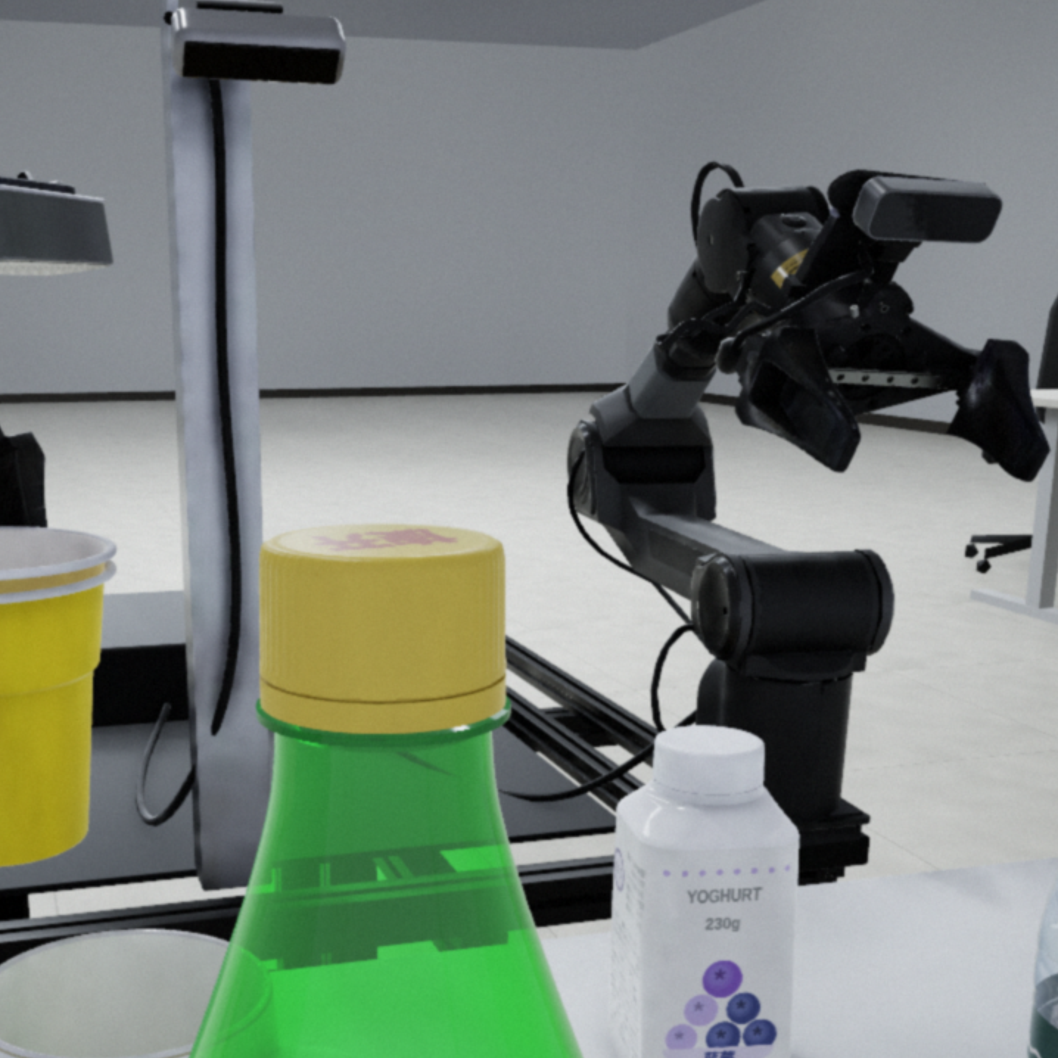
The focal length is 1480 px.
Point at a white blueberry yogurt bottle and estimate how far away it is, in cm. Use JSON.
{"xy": [697, 988], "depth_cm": 50.9}
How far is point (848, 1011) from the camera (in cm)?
59.0
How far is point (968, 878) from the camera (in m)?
0.725
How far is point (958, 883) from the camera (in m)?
0.720
